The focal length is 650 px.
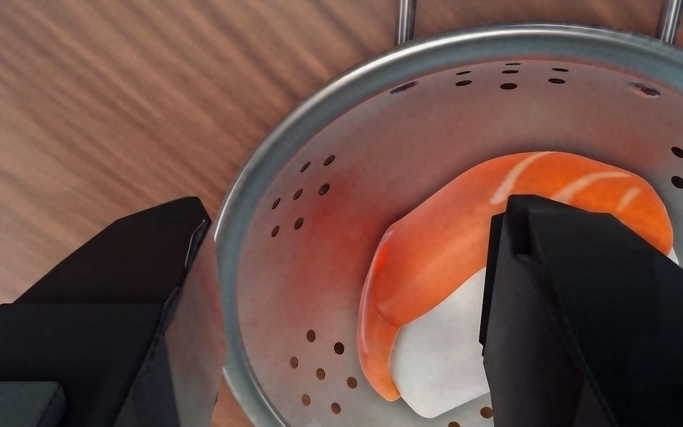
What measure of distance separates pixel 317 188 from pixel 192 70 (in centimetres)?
3.7

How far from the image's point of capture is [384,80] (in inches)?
3.42

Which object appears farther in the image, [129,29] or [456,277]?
[129,29]

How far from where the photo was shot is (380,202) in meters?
0.12

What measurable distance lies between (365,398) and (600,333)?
89mm

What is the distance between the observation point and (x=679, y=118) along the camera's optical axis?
0.309 ft

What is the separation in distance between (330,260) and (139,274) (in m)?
0.07

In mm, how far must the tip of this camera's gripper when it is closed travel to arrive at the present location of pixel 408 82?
28

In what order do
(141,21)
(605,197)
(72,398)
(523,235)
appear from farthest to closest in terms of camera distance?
(141,21)
(605,197)
(523,235)
(72,398)

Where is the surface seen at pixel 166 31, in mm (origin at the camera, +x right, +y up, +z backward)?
(-34, 35, -125)

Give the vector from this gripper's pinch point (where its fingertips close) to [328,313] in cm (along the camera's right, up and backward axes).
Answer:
(-0.4, -1.3, -4.7)

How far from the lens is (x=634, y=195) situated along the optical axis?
0.319 feet

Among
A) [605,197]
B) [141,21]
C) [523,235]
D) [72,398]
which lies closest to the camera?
[72,398]

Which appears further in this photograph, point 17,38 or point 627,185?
point 17,38

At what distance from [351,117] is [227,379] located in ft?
0.17

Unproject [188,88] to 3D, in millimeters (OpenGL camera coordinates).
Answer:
(-31, 25, -130)

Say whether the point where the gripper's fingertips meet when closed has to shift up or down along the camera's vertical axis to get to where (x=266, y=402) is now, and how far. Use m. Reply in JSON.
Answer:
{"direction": "down", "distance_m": 0.028}

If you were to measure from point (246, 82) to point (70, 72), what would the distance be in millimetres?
36

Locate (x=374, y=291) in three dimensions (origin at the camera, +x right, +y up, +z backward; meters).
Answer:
(0.005, -0.013, -0.105)

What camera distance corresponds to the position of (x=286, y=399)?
0.398 feet

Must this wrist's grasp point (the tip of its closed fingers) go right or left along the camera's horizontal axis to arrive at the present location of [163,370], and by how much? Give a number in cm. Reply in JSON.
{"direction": "left", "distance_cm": 1.6}

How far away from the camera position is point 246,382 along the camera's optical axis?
0.12 meters

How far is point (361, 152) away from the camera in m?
0.11

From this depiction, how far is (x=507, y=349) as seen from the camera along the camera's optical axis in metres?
0.07

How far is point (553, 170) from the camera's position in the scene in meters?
0.10

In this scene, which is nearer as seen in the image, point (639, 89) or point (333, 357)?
point (639, 89)

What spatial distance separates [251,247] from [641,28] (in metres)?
0.08
